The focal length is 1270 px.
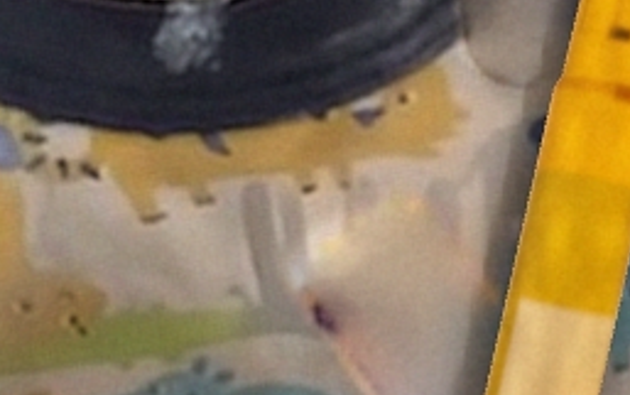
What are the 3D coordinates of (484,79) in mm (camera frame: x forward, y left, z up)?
(197, -26, 18)

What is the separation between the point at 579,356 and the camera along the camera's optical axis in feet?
0.599

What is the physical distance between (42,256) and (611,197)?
8.7 cm

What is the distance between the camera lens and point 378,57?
197mm

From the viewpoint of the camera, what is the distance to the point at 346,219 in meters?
0.199

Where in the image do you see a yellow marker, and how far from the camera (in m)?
(616, 89), 0.182 m

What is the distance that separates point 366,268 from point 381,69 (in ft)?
0.101

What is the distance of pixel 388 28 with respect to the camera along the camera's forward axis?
0.645 feet

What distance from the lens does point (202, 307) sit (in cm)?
19.9

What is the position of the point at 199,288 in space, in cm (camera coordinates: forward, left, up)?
(19.9, 1.8, -1.4)

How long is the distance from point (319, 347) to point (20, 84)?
0.201 ft

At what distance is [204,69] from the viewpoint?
7.75 inches

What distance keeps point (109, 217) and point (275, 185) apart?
26mm

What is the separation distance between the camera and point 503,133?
198 mm

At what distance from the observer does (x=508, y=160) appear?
0.198 metres
